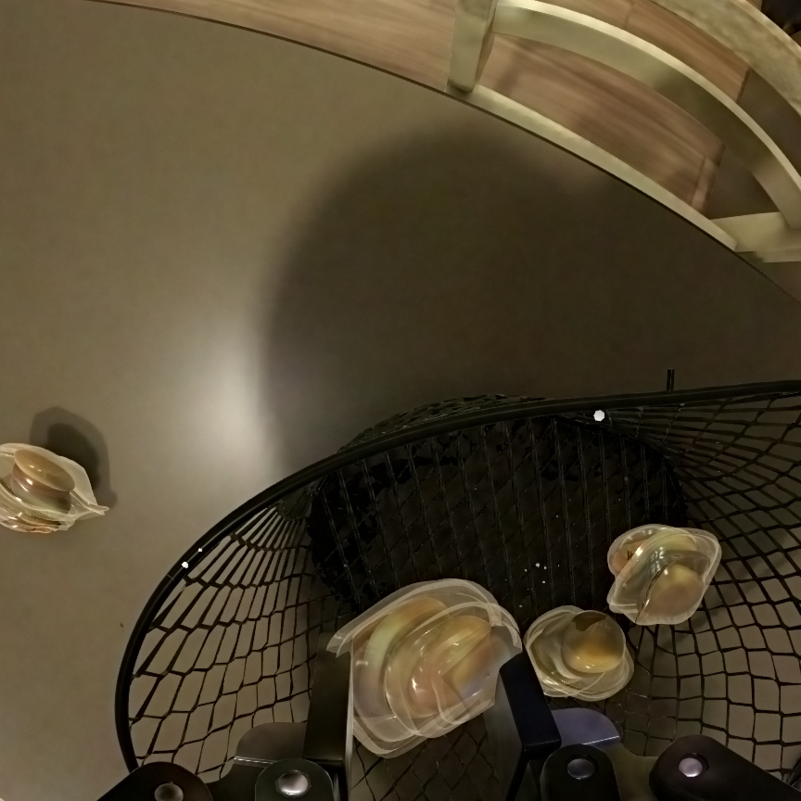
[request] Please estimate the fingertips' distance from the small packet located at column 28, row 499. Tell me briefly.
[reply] 14 centimeters away.
